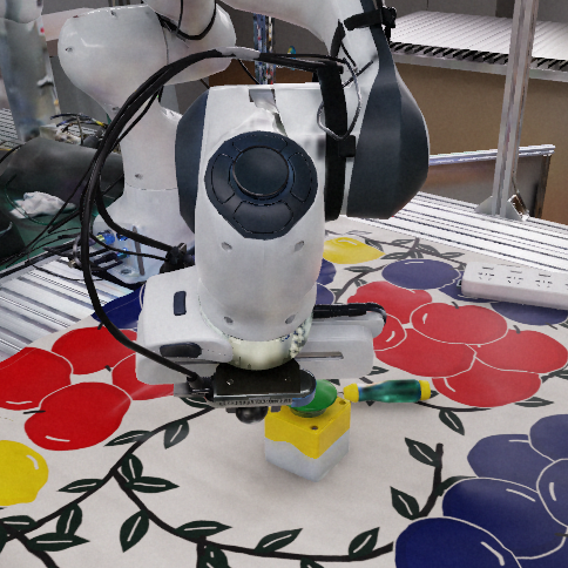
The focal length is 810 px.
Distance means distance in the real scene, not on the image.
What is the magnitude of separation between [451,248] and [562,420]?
486 mm

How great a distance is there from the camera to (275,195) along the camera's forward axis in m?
0.489

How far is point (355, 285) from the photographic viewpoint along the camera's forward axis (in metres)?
1.255

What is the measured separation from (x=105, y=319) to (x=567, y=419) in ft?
2.080

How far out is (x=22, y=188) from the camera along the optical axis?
1729 millimetres

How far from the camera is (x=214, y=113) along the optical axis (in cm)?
56.0

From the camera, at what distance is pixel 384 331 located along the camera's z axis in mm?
1131

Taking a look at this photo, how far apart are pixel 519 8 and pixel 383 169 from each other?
89.7 cm

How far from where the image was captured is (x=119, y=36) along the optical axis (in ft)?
3.521

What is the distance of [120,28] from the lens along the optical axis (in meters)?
1.076

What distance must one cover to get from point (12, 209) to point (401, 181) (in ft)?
4.138

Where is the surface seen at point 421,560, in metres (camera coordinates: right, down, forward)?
(0.130, 0.260, 0.754)

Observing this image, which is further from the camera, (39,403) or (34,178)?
(34,178)

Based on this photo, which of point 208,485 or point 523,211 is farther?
point 523,211

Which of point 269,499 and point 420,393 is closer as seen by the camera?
point 269,499

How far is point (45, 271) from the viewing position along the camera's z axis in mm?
1304

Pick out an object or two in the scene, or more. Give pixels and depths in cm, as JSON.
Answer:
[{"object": "white power strip", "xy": [481, 276], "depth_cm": 121.7}, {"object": "tissue", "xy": [47, 205], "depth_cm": 161.6}]

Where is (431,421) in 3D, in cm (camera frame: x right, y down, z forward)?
(17.2, 16.1, 94.3)
